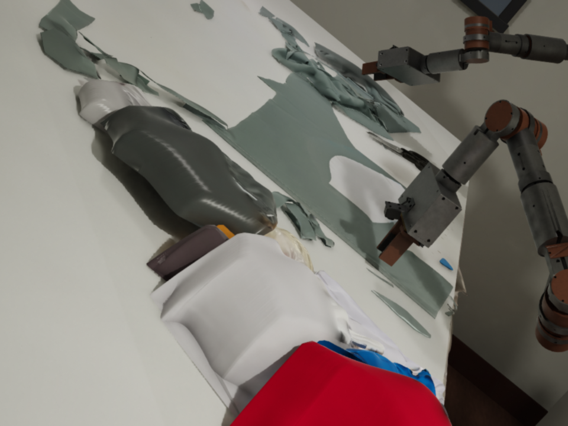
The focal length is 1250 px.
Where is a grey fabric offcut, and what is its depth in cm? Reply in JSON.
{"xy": [393, 307], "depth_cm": 195.1}
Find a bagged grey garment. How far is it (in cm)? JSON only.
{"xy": [223, 186], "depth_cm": 159.4}
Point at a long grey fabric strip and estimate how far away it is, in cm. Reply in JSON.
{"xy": [64, 48], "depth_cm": 185.4}
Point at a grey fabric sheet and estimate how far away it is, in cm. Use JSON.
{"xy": [300, 139], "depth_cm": 236.5}
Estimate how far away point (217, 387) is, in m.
1.350
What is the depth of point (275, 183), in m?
2.056
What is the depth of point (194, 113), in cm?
205.8
